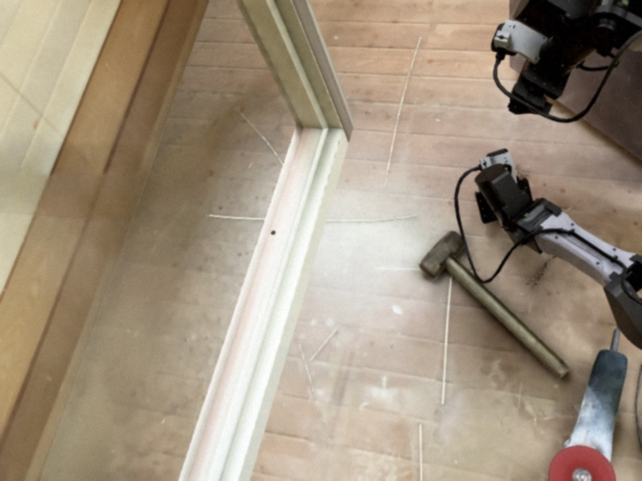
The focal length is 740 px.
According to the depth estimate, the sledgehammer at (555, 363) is 1.31 m from the camera.
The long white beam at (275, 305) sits 0.99 m from the camera.
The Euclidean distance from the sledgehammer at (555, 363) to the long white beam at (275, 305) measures 0.59 m.
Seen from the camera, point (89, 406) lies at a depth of 1.52 m.
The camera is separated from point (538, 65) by 1.12 m.
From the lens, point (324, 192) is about 1.05 m away.
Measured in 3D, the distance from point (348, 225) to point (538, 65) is 0.57 m.
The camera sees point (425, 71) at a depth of 1.68 m.
